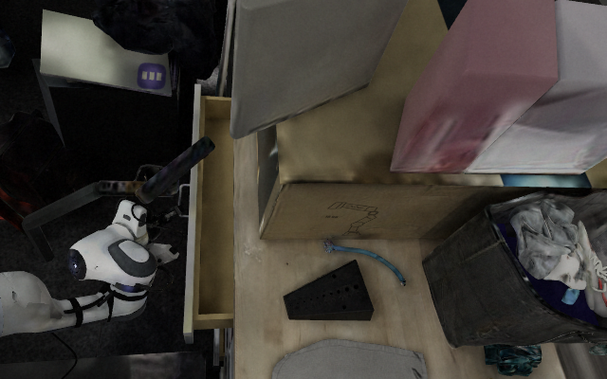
Compute the depth of the white cloth seen at (x=567, y=277) in camera coordinates. Measure in inches. Just the number.
36.4
depth from camera for the blue cord seen at (x=332, y=247)
Measure in inches. Just the number.
43.1
From the camera's point of view, is the black wedge block seen at (x=346, y=282) or the spot at (x=144, y=111) farther away?
spot at (x=144, y=111)
